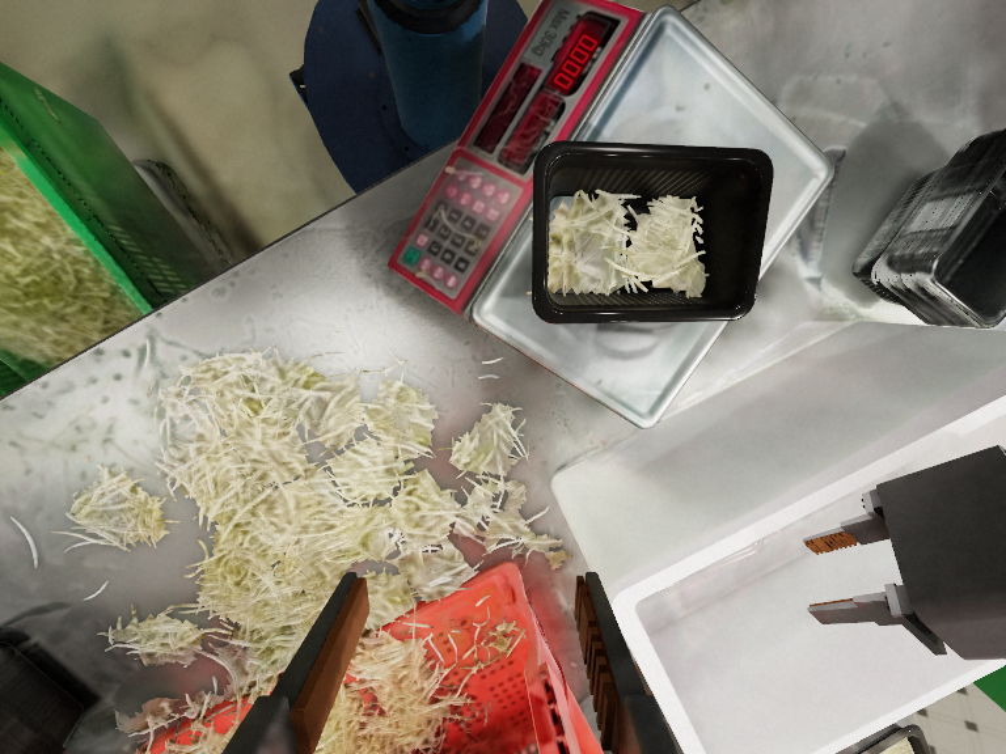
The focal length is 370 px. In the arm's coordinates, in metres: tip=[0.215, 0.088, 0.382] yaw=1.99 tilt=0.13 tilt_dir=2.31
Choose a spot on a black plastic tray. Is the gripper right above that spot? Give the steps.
Black plastic tray: at (707, 170)
Where the gripper would land: (460, 373)
Error right in the picture ≈ 0.191 m
Error up in the picture ≈ 0.185 m
Picture right, in the arm's axes = (cos(yaw), sin(yaw)) = (cos(1.99), sin(1.99)) = (-0.407, 0.913)
Picture up, in the arm's axes = (-sin(yaw), cos(yaw)) = (-0.913, -0.407)
Move = error right × picture right + error up × picture up = 0.191 × (-0.407, 0.913) + 0.185 × (-0.913, -0.407) = (-0.247, 0.099) m
New position = tip + move = (0.215, 0.088) + (-0.247, 0.099) = (-0.032, 0.187) m
Length of the move = √((-0.247)² + 0.099²) = 0.266 m
Lined up (within 0.02 m)? 0.266 ≥ 0.02, so no
